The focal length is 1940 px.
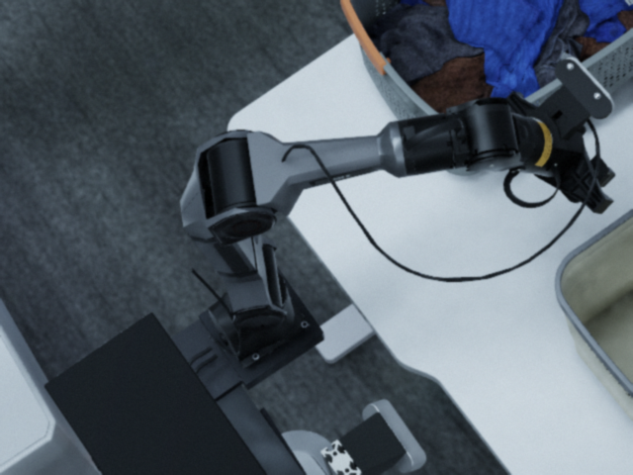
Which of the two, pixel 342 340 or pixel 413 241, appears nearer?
pixel 413 241

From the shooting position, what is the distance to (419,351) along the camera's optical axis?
235.4cm

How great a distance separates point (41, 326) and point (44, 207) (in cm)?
21.3

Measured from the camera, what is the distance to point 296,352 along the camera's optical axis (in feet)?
7.63

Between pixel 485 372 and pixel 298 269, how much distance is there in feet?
2.98

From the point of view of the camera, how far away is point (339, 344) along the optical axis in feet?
10.24

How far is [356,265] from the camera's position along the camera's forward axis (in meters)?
2.40

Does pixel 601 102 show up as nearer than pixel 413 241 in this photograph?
Yes

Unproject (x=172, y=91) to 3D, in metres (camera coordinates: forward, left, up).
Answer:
(3.351, 0.249, 0.252)

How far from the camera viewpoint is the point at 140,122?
3.34m

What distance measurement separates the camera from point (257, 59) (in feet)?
11.01

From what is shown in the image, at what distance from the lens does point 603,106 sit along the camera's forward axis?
6.503 ft

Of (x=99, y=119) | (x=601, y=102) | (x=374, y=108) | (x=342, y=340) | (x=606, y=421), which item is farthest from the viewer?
(x=99, y=119)

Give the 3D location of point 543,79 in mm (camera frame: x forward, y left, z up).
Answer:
(2371, -278, 193)

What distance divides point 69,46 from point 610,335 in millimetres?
1408

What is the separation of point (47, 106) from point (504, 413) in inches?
52.45

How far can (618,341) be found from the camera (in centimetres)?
232.6

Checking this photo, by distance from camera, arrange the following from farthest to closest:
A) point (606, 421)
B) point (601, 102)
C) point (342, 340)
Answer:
1. point (342, 340)
2. point (606, 421)
3. point (601, 102)

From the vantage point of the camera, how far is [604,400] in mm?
2308

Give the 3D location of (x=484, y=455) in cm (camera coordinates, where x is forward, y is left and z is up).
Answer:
(306.2, -26.5, -34.5)

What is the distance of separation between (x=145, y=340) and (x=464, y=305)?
0.89 meters

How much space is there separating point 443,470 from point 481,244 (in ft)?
2.48
